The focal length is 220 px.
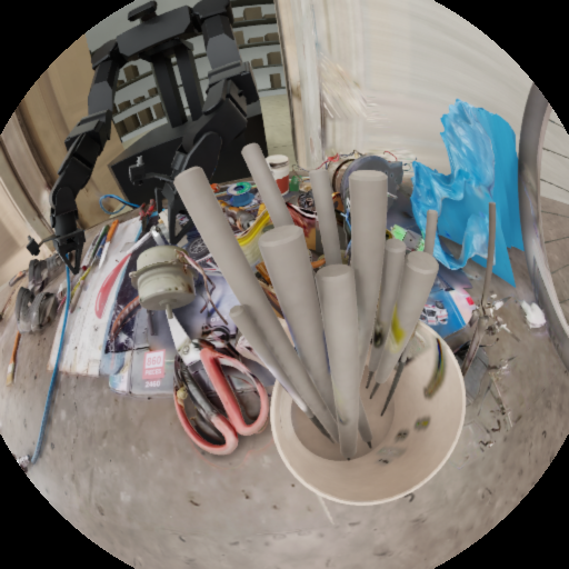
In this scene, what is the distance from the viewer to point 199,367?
240 mm

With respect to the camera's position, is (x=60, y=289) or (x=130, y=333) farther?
(x=60, y=289)

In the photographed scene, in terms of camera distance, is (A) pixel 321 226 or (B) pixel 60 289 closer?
(A) pixel 321 226

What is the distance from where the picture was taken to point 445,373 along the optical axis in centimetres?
11.1

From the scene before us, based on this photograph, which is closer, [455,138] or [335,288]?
[335,288]

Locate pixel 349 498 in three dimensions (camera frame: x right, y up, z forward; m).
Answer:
(0.033, -0.109, 0.072)

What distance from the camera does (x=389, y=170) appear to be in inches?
12.01

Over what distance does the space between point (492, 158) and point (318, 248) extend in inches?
11.42

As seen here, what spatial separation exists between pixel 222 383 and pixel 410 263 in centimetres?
20.2

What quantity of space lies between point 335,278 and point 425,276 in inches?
1.56

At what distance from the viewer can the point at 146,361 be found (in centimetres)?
24.7

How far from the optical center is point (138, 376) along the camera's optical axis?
0.769 ft

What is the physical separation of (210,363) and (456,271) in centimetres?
37.8

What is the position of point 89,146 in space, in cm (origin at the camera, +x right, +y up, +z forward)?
(-45.9, 32.6, 30.0)

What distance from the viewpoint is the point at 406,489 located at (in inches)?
2.66

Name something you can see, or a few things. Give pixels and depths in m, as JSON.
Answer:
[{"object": "red handled scissors", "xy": [231, 437], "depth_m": 0.173}, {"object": "grey round motor", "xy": [157, 275], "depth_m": 0.228}]

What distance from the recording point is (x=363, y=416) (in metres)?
0.141

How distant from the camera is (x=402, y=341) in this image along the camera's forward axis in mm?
113
